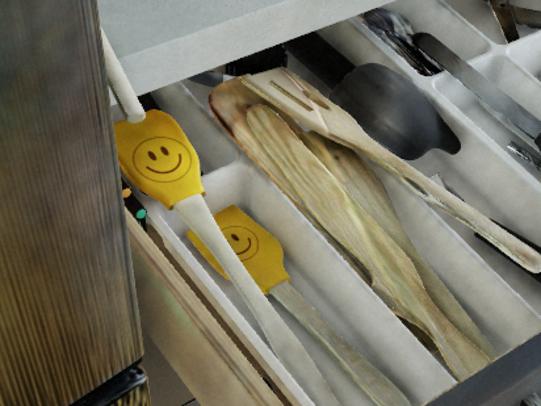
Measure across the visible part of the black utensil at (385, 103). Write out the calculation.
Physical span ~ 10.0 cm
Opposite edges: (350, 72), (434, 148)
Apparent span = sqrt((434 - 350)**2 + (148 - 72)**2) = 113 px
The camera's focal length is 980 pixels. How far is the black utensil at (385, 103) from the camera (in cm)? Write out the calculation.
Depth = focal length * physical span / apparent span = 980 * 10.0 / 113 = 86.7 cm
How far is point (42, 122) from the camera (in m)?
0.402
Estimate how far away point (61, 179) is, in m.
0.430
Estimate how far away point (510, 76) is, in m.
0.927
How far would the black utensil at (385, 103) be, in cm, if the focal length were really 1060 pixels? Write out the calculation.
Depth = focal length * physical span / apparent span = 1060 * 10.0 / 113 = 93.8 cm
